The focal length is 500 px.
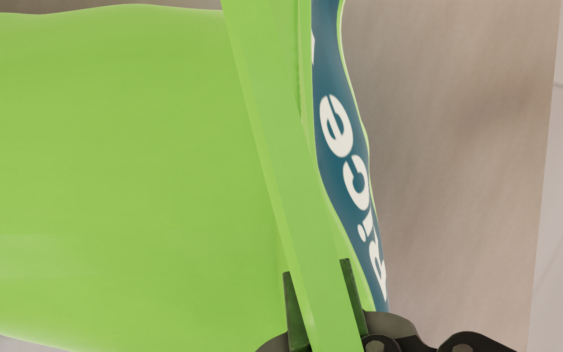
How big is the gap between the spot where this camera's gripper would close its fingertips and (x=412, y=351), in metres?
0.05

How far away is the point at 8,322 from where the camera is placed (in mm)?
294

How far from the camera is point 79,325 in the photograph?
276mm

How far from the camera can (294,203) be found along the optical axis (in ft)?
0.28

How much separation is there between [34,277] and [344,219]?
16.6 cm

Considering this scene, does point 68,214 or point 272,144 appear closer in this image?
point 272,144

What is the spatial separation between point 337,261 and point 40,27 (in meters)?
0.28

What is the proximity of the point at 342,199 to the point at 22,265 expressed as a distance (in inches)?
6.69

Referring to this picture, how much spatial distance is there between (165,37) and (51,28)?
8.0cm

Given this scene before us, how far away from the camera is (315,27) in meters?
0.23

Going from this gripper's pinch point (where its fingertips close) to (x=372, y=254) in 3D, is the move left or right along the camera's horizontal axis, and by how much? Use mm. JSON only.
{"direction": "right", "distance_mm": 34}

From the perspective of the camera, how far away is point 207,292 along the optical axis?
0.25m

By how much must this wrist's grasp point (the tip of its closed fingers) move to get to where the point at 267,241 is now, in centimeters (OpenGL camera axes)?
(-1.9, 0.6, -7.5)

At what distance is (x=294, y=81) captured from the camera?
0.560ft

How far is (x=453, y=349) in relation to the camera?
112 millimetres

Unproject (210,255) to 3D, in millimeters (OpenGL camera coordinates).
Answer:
(-34, -38, -242)

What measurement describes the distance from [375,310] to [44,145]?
18.4 cm

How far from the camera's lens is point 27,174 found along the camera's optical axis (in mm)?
252

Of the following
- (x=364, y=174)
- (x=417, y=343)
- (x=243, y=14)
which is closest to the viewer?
(x=243, y=14)

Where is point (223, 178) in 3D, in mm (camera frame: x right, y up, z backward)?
(-27, -1, -235)

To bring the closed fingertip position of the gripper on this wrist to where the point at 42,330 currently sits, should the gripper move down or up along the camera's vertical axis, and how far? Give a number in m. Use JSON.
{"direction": "down", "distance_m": 0.052}

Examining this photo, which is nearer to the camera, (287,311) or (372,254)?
(287,311)

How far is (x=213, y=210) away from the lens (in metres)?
0.24

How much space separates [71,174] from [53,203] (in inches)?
0.70

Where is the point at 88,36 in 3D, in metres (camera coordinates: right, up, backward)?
(-0.108, 0.078, -0.282)

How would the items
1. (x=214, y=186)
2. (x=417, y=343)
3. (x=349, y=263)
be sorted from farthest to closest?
1. (x=214, y=186)
2. (x=349, y=263)
3. (x=417, y=343)

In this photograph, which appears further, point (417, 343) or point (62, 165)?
point (62, 165)
